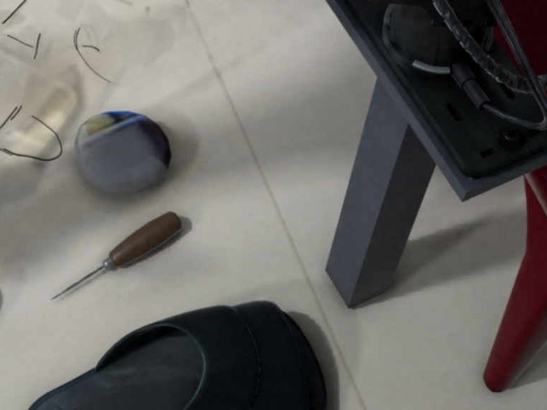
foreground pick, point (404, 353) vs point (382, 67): Point (382, 67)
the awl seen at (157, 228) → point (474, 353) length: 303 millimeters
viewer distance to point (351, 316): 1121 millimeters
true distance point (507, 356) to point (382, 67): 343 millimeters
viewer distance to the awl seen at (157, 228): 1122 millimeters
